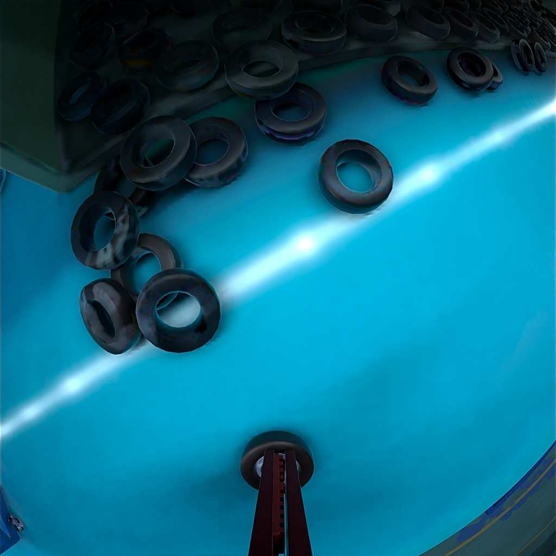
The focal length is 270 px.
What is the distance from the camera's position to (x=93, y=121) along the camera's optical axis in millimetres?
98

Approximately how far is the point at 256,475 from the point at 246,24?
0.25 m

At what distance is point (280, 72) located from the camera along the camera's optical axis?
3.94 inches

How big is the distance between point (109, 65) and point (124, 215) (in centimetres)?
12.1

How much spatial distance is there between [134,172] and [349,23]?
0.15 m

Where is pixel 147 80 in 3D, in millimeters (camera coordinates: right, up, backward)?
(-73, 111, -111)

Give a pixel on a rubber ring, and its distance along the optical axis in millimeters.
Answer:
(153, 53), 102 millimeters

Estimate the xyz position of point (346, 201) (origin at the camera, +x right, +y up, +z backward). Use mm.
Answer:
(29, 33, -110)

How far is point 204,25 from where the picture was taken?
4.46 inches

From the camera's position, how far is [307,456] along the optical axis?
0.346 feet

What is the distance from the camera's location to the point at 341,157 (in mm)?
112

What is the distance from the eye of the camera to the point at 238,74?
9.9cm

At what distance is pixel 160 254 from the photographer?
0.358ft

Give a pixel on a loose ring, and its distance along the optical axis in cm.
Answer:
[405,63], 11.5 cm

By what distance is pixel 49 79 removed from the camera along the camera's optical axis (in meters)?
0.10

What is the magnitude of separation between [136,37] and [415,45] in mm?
181
